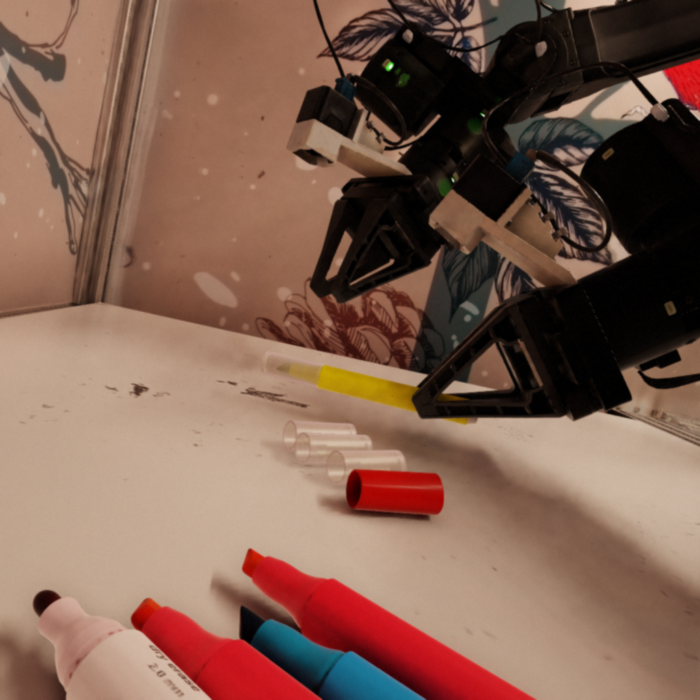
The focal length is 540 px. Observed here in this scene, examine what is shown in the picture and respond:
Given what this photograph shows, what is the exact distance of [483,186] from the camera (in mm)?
294

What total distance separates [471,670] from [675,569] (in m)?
0.171

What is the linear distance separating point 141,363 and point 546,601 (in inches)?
11.78

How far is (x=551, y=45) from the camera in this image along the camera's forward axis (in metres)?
0.407

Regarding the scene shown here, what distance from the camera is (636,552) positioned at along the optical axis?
24.4cm

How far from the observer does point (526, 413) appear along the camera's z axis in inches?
11.69

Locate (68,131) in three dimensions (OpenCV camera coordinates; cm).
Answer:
(-29.9, -23.2, 57.1)

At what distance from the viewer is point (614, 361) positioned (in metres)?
0.260

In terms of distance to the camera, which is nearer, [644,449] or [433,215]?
[433,215]

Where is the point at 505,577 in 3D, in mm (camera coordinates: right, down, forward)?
(55, 81, 190)

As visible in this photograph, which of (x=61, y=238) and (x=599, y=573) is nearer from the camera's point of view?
(x=599, y=573)

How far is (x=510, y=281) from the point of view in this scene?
2.395ft

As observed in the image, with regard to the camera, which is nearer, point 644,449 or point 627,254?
point 644,449

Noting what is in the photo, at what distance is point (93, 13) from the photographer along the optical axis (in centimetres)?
56.3

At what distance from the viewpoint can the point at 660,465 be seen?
0.453 metres

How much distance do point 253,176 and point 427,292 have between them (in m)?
0.270

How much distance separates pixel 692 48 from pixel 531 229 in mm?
274
